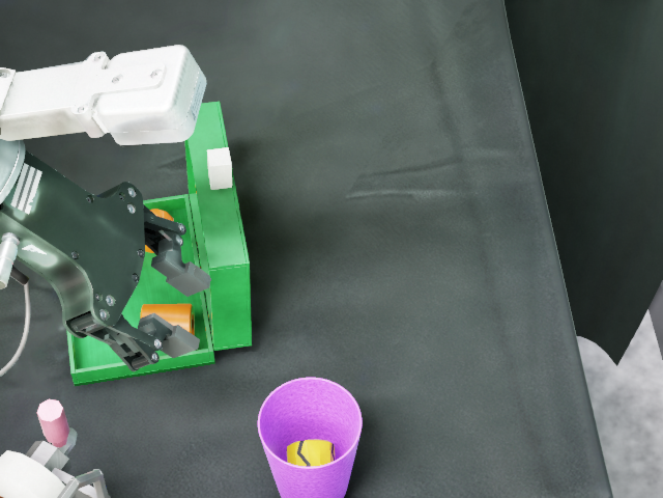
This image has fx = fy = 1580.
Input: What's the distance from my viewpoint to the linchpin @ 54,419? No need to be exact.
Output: about 89 cm
